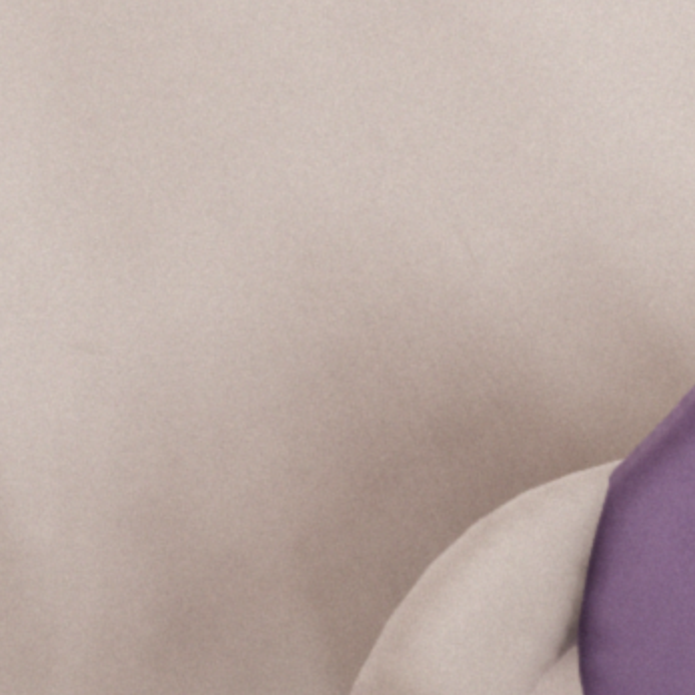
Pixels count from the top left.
Quick one: depth of the point at 381,423 in cm? A rough figure will do. Digits only. Answer: 21
I need the depth offset of the point at 603,451 relative to the point at 305,691, please. (Unit: cm) A rough figure will do. Digits only. Answer: 4
Is it the case that the point at 387,393 lies farther from the camera than the point at 497,541? Answer: Yes
How far are the point at 603,451 and the point at 381,423 from each other in cm? A rough figure will do. Digits only. Answer: 5
